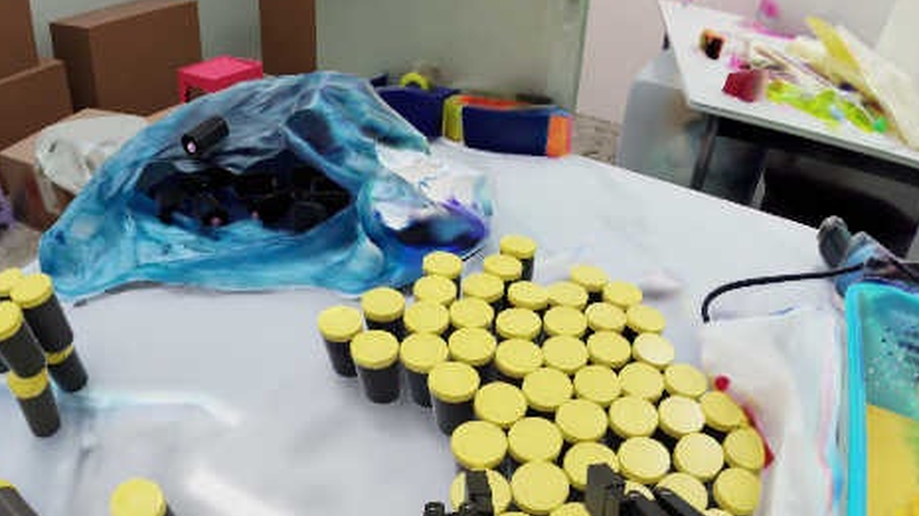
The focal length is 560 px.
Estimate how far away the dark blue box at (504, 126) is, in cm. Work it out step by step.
Actual span ≈ 17.7 cm
Opposite edges: (443, 119), (570, 134)
Span in pixels = √((570 - 443)² + (134 - 119)²) = 128 px
Distance = focal length · actual span / span in pixels = 560 · 17.7 / 128 = 77.4 cm
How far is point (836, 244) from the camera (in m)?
0.49
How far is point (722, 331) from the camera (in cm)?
36.8
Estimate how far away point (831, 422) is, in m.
0.24
